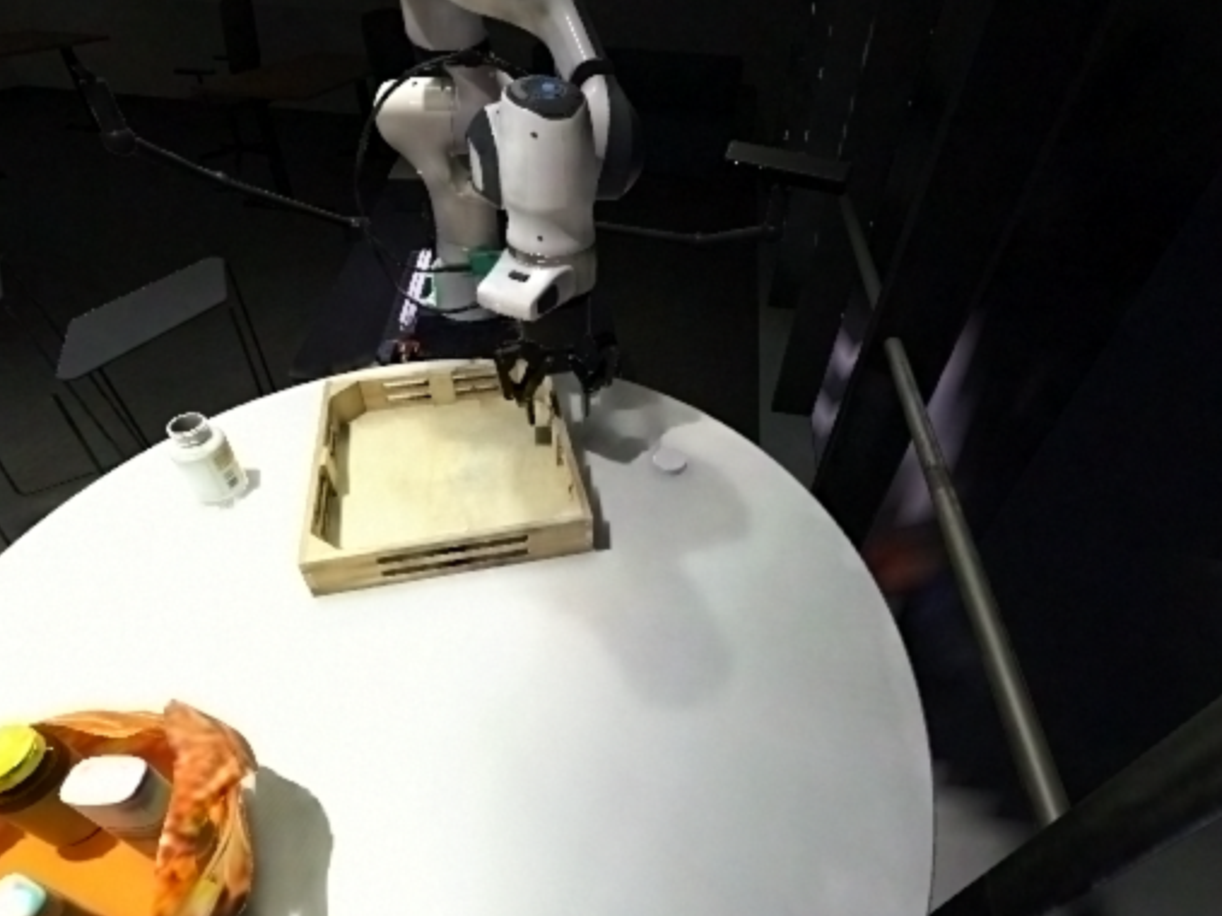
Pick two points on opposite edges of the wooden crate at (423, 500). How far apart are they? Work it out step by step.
True size ≈ 28.3 cm
Edges: (308, 490), (573, 448)
Apparent size = √((573 - 308)² + (490 - 448)²) = 268 px
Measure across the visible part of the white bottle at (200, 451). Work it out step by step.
True size ≈ 10.6 cm
Edges: (182, 415), (226, 503)
Apparent size = √((226 - 182)² + (503 - 415)²) = 98 px
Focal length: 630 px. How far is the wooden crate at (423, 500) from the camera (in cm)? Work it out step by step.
Depth = focal length · true size / apparent size = 630 · 28.3 / 268 = 66.5 cm
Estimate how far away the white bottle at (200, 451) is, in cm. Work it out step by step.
Depth = focal length · true size / apparent size = 630 · 10.6 / 98 = 68.1 cm
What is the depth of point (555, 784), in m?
0.49
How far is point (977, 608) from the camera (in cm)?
81.5
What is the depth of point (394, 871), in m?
0.45
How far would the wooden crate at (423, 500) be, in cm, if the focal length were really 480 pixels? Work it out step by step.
Depth = focal length · true size / apparent size = 480 · 28.3 / 268 = 50.7 cm
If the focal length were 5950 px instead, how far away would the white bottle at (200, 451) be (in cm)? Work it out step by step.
Depth = focal length · true size / apparent size = 5950 · 10.6 / 98 = 643.6 cm
